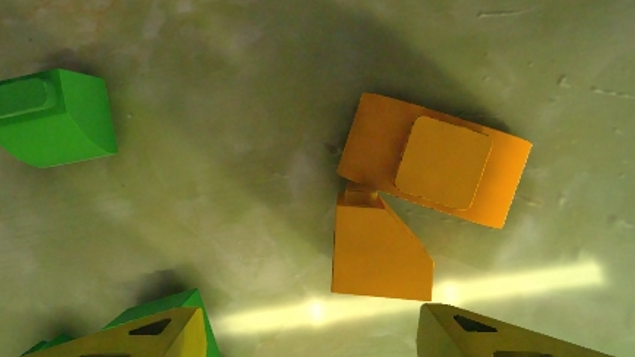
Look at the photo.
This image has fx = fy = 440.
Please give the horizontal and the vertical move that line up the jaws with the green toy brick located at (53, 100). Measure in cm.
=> left: 9 centimetres, up: 3 centimetres
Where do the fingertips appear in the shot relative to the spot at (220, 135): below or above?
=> below
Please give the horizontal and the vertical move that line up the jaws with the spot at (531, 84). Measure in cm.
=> right: 8 centimetres, up: 3 centimetres
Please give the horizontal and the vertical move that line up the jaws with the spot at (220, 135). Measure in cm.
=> left: 4 centimetres, up: 1 centimetre
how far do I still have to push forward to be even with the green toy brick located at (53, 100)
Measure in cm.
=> 7 centimetres
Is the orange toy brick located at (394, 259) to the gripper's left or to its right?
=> right
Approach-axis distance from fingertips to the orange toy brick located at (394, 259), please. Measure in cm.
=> 4 centimetres
